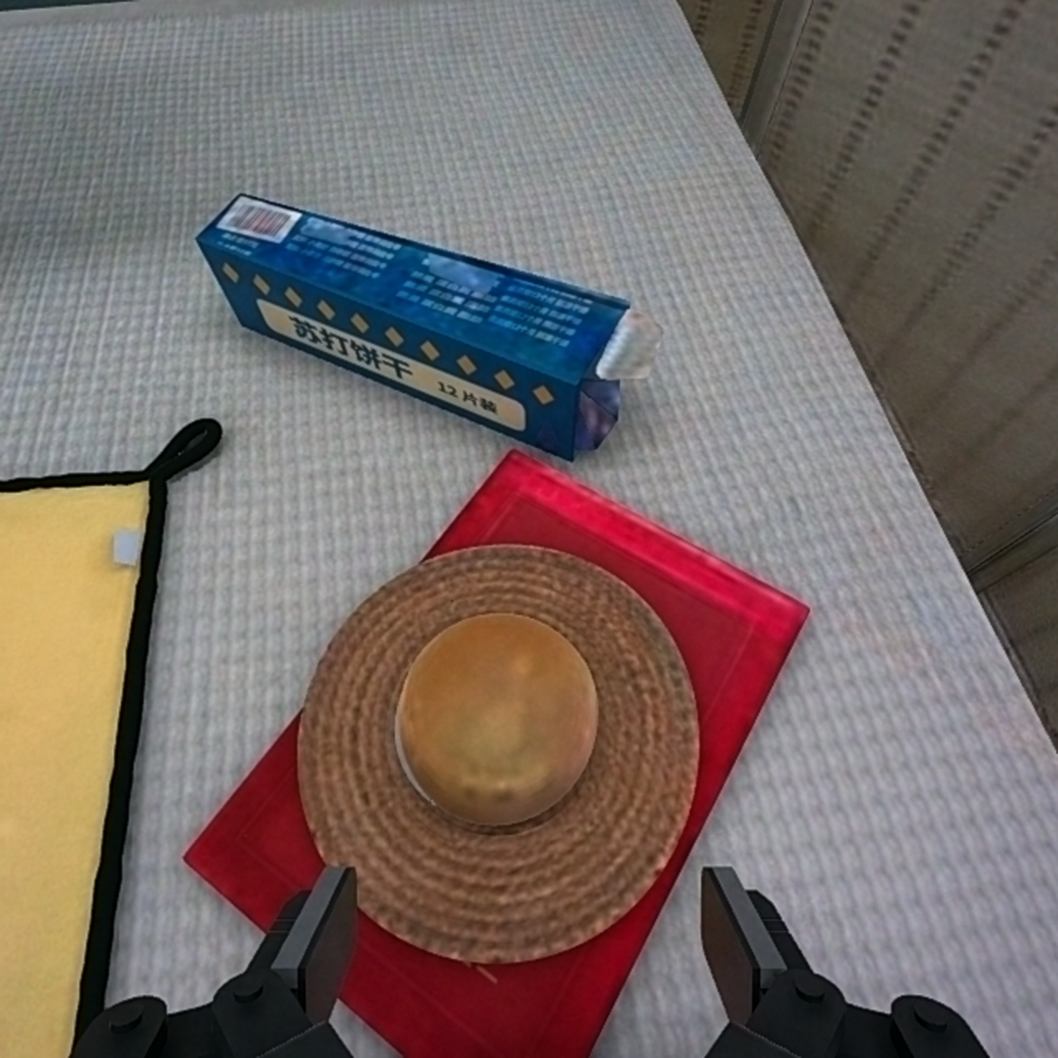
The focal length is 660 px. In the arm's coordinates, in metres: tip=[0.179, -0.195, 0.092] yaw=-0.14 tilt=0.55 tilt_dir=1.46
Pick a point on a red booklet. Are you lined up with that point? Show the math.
Red booklet: at (407, 1000)
Where the gripper would land: (532, 886)
Gap right in the image ~ -0.042 m
Gap up in the image ~ -0.033 m
Image right, in the arm's axes = (cos(yaw), sin(yaw)) = (cos(-0.14), sin(-0.14)) = (0.990, -0.140)
Image up, in the arm's axes = (-sin(yaw), cos(yaw)) = (0.140, 0.990)
Move = gap right * image right + gap up * image up = -0.042 * (0.990, -0.140) + (-0.033) * (0.140, 0.990) = (-0.046, -0.027) m
Goal = tip + move = (0.179, -0.195) + (-0.046, -0.027) = (0.133, -0.222) m
Length of the move = sqrt((-0.046)**2 + (-0.027)**2) = 0.053 m
Lined up (within 0.02 m)? 0.053 >= 0.02, so no
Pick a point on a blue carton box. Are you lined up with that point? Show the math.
Blue carton box: at (483, 366)
Where the gripper would land: (532, 886)
Gap right in the image ~ -0.022 m
Gap up in the image ~ 0.210 m
Image right, in the arm's axes = (cos(yaw), sin(yaw)) = (cos(-0.14), sin(-0.14)) = (0.990, -0.140)
Image up, in the arm's axes = (-sin(yaw), cos(yaw)) = (0.140, 0.990)
Move = gap right * image right + gap up * image up = -0.022 * (0.990, -0.140) + 0.210 * (0.140, 0.990) = (0.008, 0.211) m
Goal = tip + move = (0.179, -0.195) + (0.008, 0.211) = (0.187, 0.016) m
Length of the move = sqrt(0.008**2 + 0.211**2) = 0.211 m
Lined up (within 0.02 m)? 0.211 >= 0.02, so no
